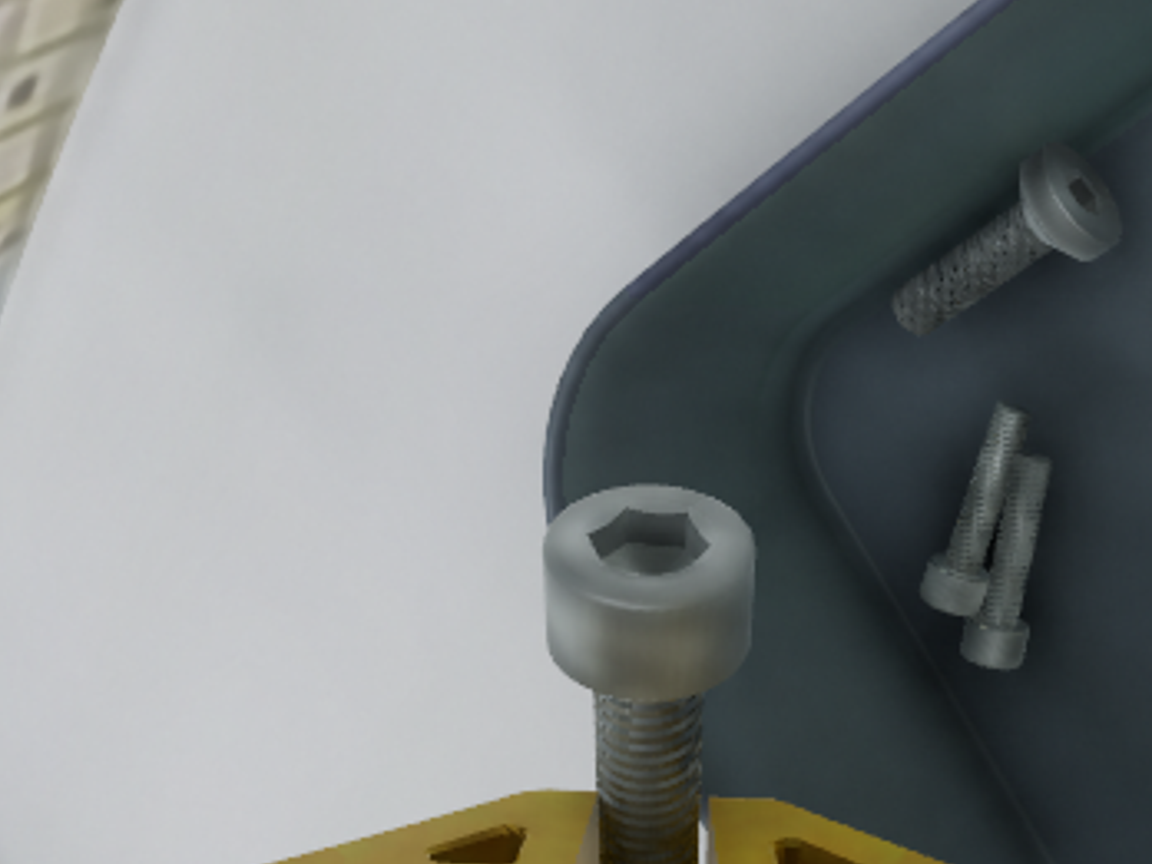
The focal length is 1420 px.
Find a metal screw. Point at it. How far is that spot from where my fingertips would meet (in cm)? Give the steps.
Where the fingertips would meet: pixel (647, 848), depth ~ 9.6 cm
Metal screw: pixel (991, 259), depth ~ 14.9 cm
Ahead = object depth - fingertip depth = 14.9 - 9.6 = 5.3 cm
Right of the fingertips ~ 3.5 cm
Down from the fingertips ~ -4.6 cm
Distance = sqrt(ahead**2 + right**2 + down**2) = sqrt(5.3**2 + 3.5**2 + (-4.6)**2) = 7.8 cm
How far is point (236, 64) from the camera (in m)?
0.221
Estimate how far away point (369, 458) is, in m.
0.217
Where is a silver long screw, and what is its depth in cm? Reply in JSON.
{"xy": [653, 660], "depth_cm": 7.9}
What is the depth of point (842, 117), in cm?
11.9
